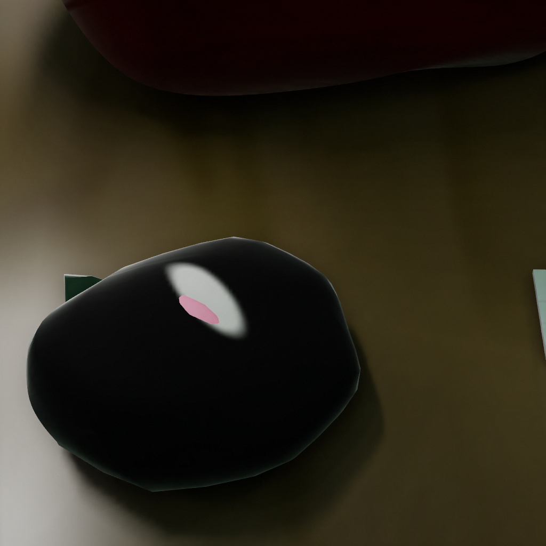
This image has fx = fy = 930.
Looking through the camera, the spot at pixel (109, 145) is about 43.0 cm away.
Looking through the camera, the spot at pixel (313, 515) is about 30.8 cm away.
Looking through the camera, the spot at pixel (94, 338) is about 29.8 cm away.
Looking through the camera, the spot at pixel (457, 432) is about 32.5 cm away.
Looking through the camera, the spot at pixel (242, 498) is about 31.3 cm away.
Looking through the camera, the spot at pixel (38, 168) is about 42.2 cm away.
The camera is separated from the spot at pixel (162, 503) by 31.3 cm.
